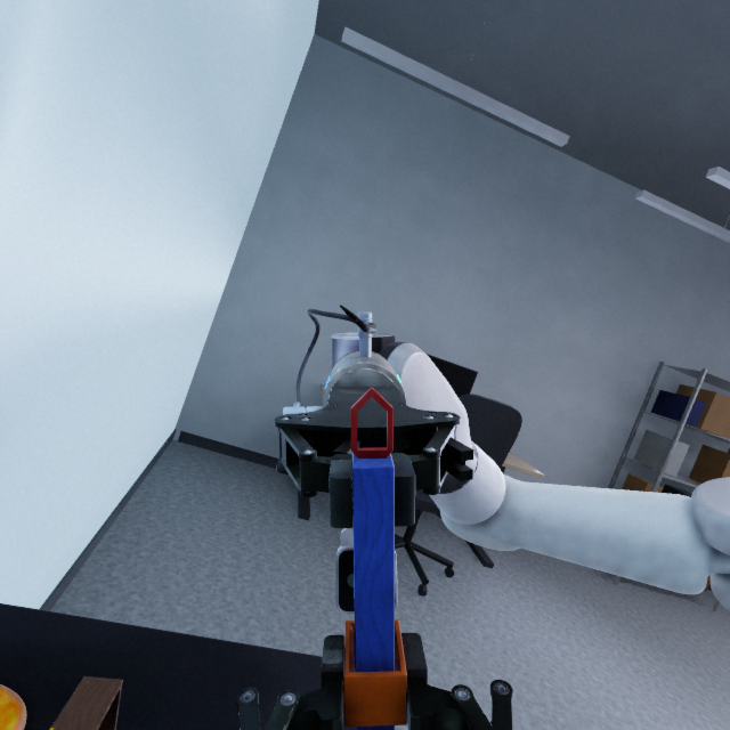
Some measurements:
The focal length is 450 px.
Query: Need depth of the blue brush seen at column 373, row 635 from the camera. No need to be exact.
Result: about 0.16 metres
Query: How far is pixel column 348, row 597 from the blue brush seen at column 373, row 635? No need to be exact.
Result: about 0.16 metres
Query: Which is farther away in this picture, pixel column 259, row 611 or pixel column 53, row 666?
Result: pixel column 259, row 611
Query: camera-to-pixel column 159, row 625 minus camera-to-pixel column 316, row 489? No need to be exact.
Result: about 1.42 metres
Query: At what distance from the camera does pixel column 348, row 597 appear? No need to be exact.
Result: about 0.30 metres
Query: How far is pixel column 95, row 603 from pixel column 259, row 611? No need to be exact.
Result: about 0.61 metres
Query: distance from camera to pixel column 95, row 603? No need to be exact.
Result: about 1.59 metres
